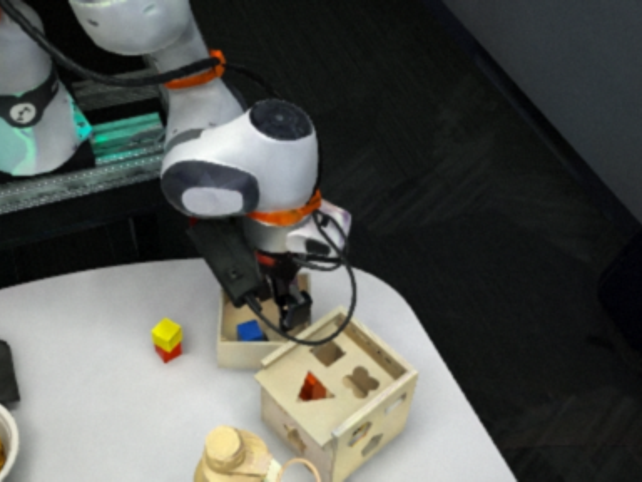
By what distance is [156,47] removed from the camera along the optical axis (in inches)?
31.61

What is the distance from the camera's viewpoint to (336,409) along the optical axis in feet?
3.32

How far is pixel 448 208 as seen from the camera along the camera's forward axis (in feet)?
8.22

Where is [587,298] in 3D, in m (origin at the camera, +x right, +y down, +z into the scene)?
(0.725, 0.157, 2.304)

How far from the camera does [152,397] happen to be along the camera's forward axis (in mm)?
1155

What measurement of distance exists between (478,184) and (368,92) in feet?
1.76

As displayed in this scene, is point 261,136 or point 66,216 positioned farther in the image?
point 66,216

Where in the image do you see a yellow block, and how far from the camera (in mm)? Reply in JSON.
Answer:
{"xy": [171, 333], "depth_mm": 1159}

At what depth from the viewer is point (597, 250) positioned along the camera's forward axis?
7.963ft

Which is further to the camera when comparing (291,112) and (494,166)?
(494,166)

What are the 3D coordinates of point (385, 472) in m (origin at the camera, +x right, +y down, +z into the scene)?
(0.084, 0.303, 1.101)

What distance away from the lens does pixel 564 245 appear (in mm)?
2433

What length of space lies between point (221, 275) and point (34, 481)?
0.37 m

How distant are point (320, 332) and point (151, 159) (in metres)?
0.41

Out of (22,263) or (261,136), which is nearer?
(261,136)

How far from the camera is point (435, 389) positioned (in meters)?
1.19

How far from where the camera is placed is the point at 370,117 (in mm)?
2768

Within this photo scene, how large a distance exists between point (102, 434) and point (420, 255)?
1402 mm
